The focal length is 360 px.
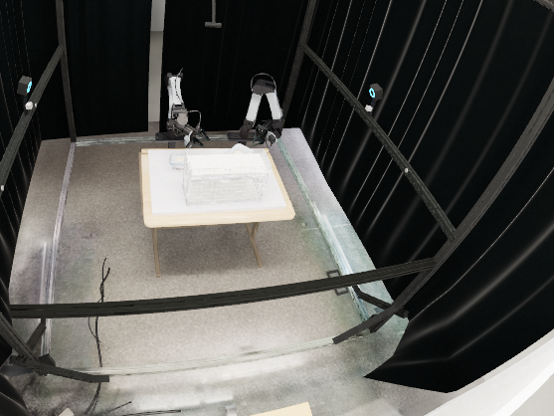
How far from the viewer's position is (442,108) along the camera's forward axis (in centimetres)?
178.6

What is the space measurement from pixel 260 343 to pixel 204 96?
6.818 ft

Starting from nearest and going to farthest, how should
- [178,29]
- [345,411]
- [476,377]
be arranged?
1. [476,377]
2. [345,411]
3. [178,29]

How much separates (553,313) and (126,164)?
2.88 m

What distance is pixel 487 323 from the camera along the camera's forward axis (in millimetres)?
1410

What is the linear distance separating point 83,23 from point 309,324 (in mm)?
2589

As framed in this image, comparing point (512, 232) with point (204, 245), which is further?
point (204, 245)

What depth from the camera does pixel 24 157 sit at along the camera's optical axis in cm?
214.5

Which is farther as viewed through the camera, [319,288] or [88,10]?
[88,10]

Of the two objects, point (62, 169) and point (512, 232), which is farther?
point (62, 169)

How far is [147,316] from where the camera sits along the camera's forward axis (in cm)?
189.8

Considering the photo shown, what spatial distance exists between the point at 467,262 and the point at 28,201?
291.6 centimetres

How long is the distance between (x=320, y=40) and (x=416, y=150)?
55.35 inches

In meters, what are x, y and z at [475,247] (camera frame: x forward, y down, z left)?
(1.760, 0.216, -1.087)

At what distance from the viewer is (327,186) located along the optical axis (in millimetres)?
3093

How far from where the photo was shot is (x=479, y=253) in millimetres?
1736

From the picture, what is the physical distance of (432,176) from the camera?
76.28 inches

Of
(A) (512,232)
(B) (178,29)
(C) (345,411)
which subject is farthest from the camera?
(B) (178,29)

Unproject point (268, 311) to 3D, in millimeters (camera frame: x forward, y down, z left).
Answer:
(2135, 624, 44)

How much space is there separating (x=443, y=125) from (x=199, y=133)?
133.9 cm

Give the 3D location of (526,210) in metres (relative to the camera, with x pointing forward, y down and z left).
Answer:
(1.389, 0.023, -1.150)

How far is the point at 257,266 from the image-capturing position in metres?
2.35

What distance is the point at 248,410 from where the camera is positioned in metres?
1.68
